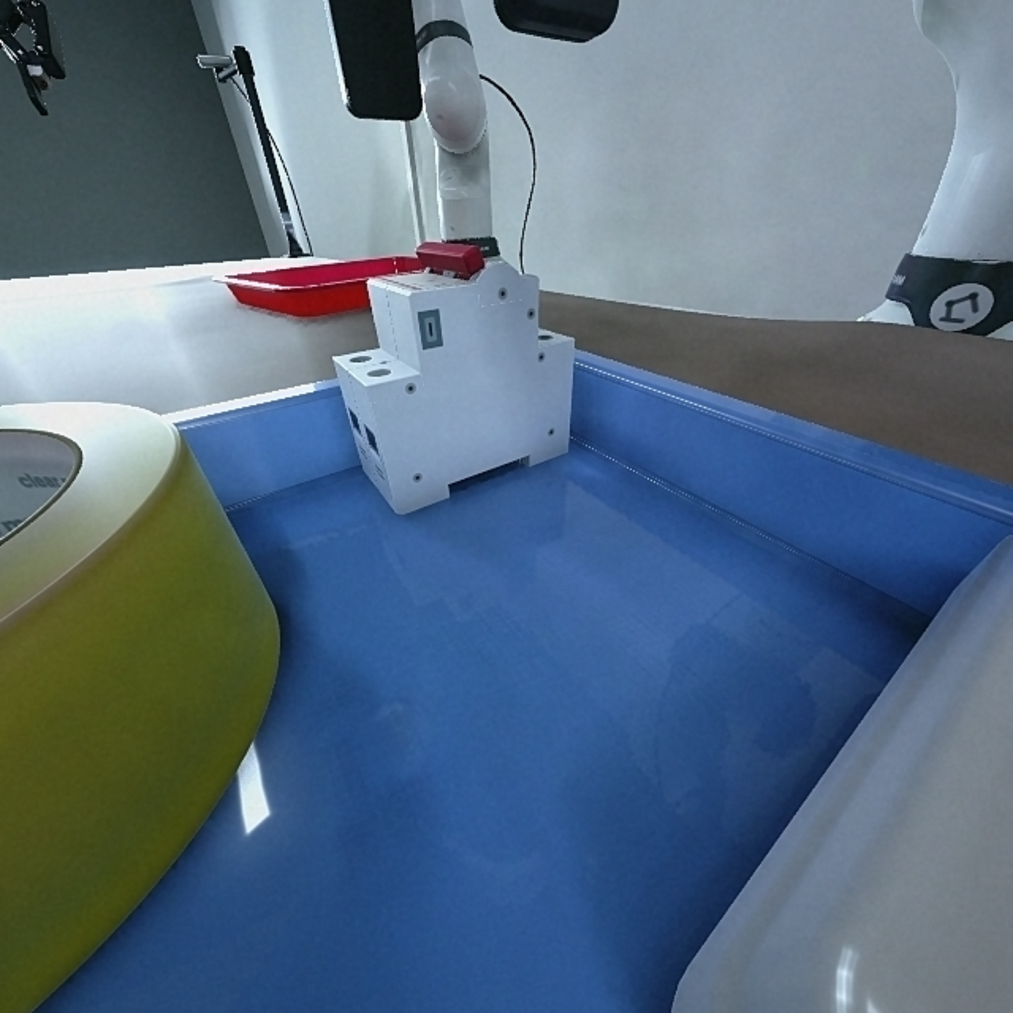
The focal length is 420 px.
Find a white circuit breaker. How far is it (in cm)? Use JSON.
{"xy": [470, 350], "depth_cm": 12.9}
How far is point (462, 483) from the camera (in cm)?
15.9
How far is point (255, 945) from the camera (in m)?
0.060
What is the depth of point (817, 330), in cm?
32.9
